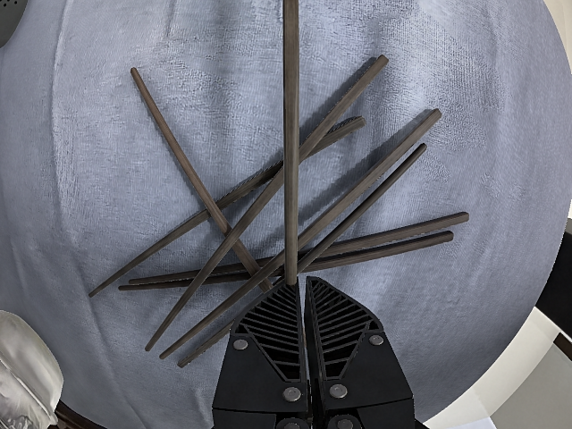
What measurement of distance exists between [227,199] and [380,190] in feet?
0.28

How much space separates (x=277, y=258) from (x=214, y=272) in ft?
0.15

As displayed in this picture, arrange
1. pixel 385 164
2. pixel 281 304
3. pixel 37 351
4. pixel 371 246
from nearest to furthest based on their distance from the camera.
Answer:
1. pixel 281 304
2. pixel 385 164
3. pixel 371 246
4. pixel 37 351

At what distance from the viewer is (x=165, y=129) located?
0.13m

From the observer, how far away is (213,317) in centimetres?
14.3

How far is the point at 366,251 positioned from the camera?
0.502 feet

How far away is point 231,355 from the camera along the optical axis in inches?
2.65

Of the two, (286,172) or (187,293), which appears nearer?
(286,172)

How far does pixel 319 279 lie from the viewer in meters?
0.11

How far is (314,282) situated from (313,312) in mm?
24

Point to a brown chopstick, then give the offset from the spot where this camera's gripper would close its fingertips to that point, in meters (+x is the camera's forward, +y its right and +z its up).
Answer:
(290,235), offset (-0.018, 0.000, 0.033)

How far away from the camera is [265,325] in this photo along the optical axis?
82 mm

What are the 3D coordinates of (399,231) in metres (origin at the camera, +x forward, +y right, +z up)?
(0.148, 0.071, -0.010)

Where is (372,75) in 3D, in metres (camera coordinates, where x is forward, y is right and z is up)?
(0.120, 0.047, 0.076)

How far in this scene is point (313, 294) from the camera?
100 mm

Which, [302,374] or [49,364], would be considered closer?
[302,374]

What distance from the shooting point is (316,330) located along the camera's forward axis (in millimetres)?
79

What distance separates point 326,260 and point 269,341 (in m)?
0.09
